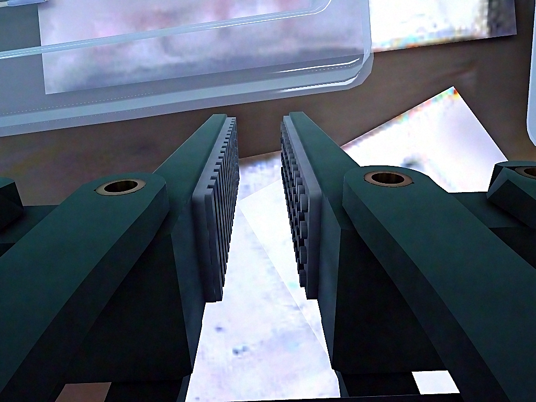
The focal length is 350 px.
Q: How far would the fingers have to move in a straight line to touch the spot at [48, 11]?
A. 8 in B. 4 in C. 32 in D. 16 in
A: B. 4 in
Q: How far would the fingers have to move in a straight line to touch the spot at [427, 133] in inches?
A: 3 in.
